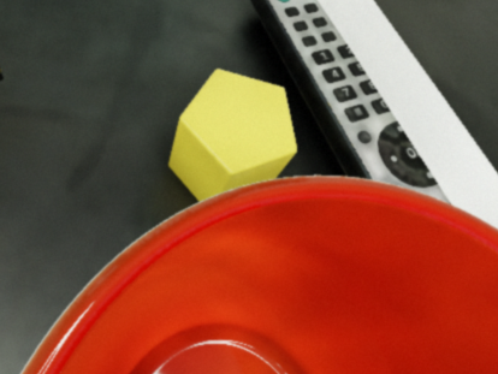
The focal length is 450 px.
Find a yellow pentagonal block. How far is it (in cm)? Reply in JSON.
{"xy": [241, 125], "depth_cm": 15.1}
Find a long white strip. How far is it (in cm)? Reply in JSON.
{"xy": [444, 136], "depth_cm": 18.1}
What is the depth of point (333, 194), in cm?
6.5
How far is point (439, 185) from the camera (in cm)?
17.3
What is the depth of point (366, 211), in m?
0.07
